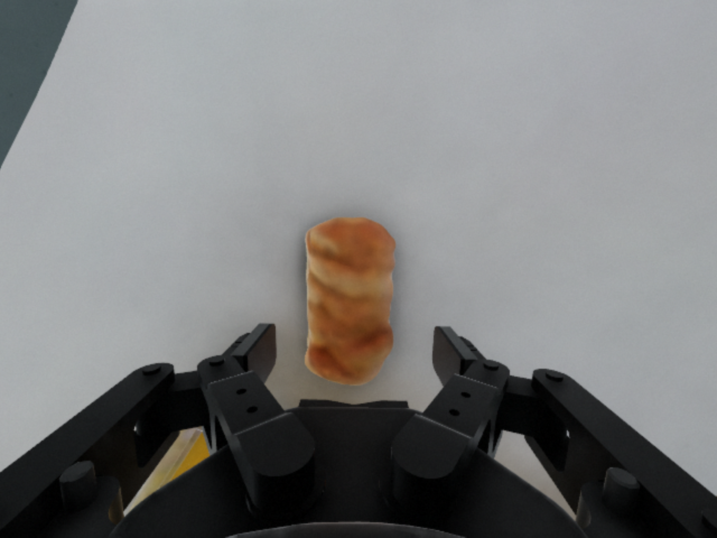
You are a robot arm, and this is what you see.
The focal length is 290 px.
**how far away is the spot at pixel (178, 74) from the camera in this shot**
~7.4 inches

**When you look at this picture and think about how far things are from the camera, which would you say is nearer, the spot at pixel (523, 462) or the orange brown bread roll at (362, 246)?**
the orange brown bread roll at (362, 246)

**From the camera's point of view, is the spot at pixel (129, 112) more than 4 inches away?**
yes

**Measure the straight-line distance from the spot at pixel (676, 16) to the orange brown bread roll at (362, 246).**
~9.6 inches

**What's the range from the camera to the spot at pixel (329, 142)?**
~7.7 inches

